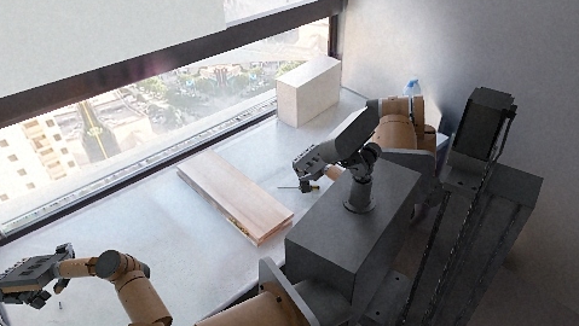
<question>Could you check if the light wooden board at (224,191) is closer to the camera than 80 cm?</question>
<answer>no</answer>
<question>what is distance of the large white box at (300,97) to the camera
In cm, please. Round it. Number only.</question>
<answer>184</answer>
<question>How far does the camera sit from the spot at (301,179)? In cm, please. Round it. Number only.</question>
<answer>141</answer>
<question>Which is farther out, the spot at (400,150) or the spot at (476,126)?</question>
<answer>spot at (400,150)</answer>
